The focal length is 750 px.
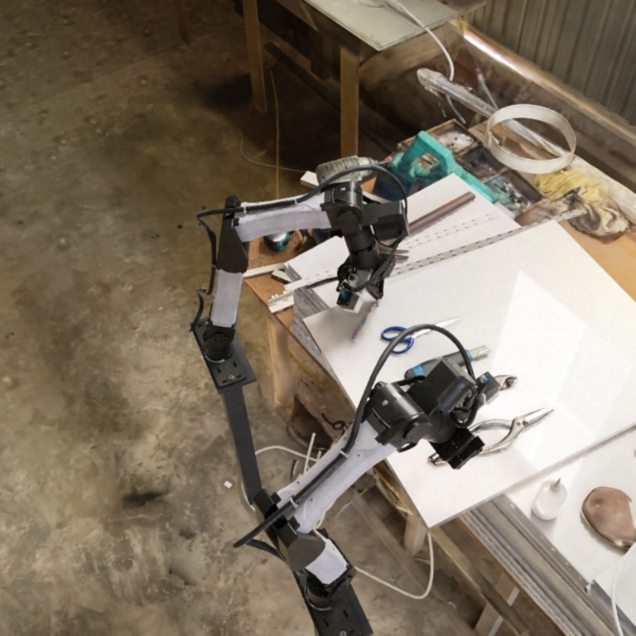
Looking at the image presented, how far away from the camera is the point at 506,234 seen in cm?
171.7

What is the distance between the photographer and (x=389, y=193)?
2.09 m

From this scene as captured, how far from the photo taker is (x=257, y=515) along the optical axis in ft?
3.63

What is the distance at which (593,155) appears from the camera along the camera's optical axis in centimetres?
265.6

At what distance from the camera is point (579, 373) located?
146.0 centimetres

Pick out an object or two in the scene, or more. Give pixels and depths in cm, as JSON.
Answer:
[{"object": "crumpled rag", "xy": [608, 212], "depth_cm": 199.9}, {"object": "white glue bottle", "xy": [546, 503], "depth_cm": 125.4}]

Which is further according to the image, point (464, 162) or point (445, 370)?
point (464, 162)

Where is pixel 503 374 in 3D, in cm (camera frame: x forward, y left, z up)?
(146.2, -36.4, -11.1)

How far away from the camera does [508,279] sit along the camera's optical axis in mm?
1612

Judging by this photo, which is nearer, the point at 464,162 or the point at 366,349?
the point at 366,349

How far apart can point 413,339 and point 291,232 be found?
2.075 feet

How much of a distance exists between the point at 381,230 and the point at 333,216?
0.332ft

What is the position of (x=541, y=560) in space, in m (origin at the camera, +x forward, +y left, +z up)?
(1.339, -0.400, -0.434)

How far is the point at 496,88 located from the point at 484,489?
2029mm

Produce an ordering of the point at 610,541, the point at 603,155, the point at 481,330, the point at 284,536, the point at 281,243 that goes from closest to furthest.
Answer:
the point at 284,536 < the point at 610,541 < the point at 481,330 < the point at 281,243 < the point at 603,155

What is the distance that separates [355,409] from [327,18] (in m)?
1.92

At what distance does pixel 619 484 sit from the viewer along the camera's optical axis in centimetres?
133.5

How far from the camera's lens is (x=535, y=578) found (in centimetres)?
139.4
